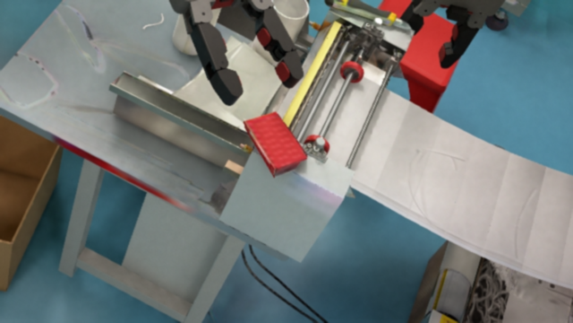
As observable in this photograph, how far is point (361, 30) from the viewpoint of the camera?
189.4 centimetres

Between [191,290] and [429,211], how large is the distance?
684mm

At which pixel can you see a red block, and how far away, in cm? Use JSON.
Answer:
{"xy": [269, 134], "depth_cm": 159.4}

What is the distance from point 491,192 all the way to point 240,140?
527 mm

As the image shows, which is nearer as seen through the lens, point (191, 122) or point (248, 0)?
point (248, 0)

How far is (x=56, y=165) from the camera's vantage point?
2239mm

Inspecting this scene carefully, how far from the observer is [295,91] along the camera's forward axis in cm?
188.5

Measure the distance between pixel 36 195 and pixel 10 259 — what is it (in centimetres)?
15.8

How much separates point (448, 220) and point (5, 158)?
3.896ft

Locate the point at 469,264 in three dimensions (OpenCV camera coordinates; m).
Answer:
(0.406, 0.227, 1.963)

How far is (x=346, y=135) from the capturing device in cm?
177.9

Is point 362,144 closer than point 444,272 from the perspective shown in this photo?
Yes

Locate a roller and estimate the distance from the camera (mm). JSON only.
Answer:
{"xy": [349, 74], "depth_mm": 1841}

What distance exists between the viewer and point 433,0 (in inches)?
73.74

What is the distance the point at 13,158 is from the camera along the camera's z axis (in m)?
2.290

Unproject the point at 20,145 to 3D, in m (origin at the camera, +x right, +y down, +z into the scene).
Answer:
(-0.675, -0.040, 2.244)

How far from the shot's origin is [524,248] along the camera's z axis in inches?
68.35

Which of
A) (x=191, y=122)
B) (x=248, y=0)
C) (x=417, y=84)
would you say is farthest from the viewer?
(x=417, y=84)

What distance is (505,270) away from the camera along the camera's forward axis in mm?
2223
